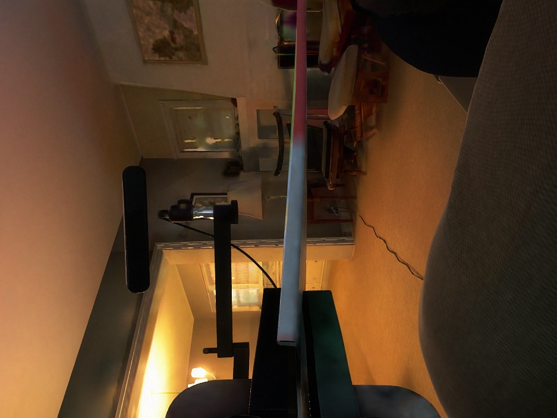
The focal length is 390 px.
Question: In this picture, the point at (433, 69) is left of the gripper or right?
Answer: right

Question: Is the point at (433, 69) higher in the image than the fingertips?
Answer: yes

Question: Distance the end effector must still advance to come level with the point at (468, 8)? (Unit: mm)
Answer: 268

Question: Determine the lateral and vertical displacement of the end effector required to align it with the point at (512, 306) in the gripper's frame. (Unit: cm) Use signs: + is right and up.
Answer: (+13.8, -7.5)

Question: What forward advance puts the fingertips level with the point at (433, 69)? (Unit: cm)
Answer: 33.9

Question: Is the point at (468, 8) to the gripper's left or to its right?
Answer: right

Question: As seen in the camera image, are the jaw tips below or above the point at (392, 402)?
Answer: above

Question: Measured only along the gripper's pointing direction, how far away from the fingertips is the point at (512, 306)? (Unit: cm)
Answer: 13.1

